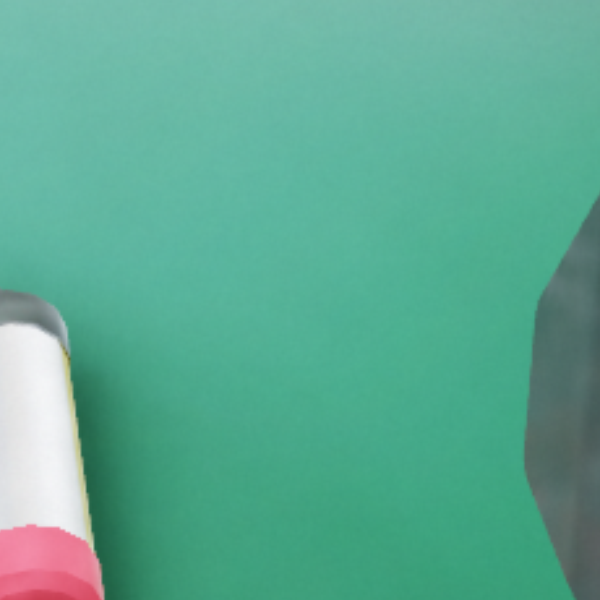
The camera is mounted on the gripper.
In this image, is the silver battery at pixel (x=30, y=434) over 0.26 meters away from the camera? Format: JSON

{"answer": false}

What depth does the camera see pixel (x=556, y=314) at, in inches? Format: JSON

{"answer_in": 3.7}

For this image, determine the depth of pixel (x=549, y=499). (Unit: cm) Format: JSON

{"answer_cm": 9.6}

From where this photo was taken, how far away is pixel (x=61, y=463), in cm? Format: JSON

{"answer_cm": 19.7}

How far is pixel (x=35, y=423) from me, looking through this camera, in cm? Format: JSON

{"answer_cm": 20.0}

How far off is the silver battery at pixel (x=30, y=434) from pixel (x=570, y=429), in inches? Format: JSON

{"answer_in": 4.7}

